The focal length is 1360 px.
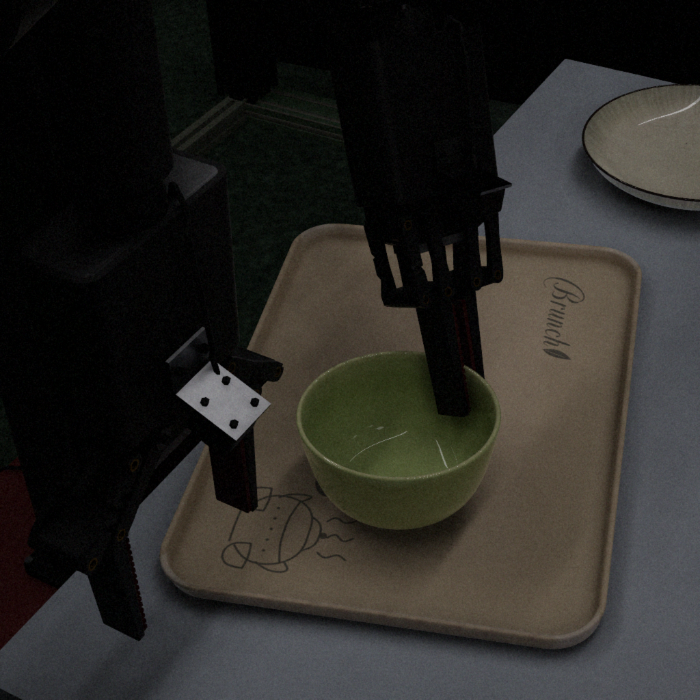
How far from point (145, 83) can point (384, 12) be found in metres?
0.314

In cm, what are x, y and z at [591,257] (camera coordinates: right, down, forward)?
(18.4, -7.1, 103.5)

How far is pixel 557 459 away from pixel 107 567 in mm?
357

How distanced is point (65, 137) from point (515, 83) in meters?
1.943

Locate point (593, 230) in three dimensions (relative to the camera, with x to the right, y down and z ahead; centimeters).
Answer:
(19.2, -9.4, 107.5)

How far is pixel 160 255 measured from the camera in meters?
0.548

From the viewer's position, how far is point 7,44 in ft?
1.321

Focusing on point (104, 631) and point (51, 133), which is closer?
point (51, 133)

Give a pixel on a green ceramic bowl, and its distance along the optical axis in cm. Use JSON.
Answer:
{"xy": [368, 407], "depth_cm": 86.9}

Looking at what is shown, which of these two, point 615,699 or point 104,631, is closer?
point 615,699

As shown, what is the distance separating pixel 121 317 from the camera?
53.9 cm

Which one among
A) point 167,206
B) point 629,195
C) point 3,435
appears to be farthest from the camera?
point 3,435

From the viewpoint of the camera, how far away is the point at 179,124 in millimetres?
2433

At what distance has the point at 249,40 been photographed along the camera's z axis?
2.320m

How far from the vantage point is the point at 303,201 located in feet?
7.293

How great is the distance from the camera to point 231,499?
71.6 centimetres

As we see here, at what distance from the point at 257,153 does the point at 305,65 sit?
0.933ft

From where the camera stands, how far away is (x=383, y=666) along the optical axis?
761 mm
